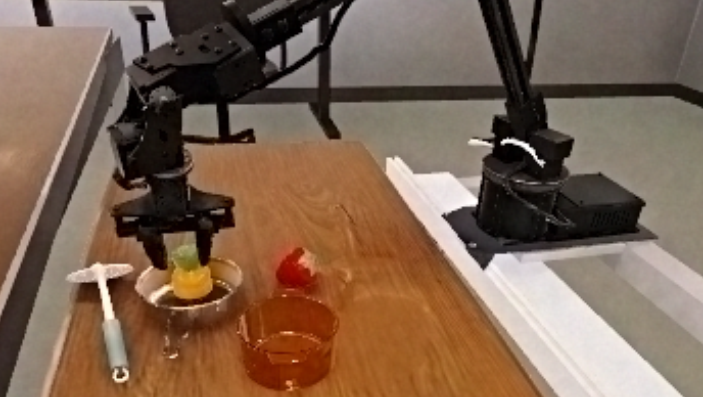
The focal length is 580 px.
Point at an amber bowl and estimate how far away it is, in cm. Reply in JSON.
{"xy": [303, 357], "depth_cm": 43.8}
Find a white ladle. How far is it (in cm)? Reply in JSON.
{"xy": [117, 353], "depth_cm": 47.1}
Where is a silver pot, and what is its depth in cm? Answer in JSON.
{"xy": [178, 318], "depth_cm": 51.2}
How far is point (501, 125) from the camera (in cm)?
66.1
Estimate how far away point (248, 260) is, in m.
0.64
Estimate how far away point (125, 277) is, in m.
0.59
